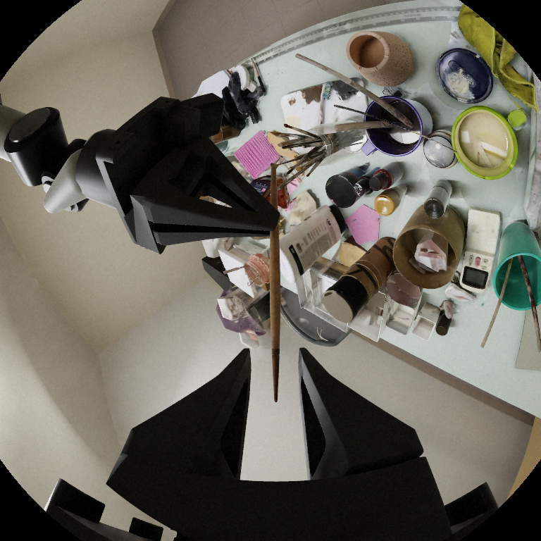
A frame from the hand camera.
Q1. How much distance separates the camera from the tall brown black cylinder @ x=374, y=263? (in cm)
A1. roughly 38.2cm

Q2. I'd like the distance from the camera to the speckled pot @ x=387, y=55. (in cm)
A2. roughly 17.1cm

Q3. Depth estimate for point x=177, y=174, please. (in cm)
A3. roughly 12.1cm

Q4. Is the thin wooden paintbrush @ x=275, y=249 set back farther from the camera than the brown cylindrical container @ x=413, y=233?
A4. no

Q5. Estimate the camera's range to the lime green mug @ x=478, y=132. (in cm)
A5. roughly 16.5cm

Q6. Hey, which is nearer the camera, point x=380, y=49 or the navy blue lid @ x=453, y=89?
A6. the navy blue lid @ x=453, y=89

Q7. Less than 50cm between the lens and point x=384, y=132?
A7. yes

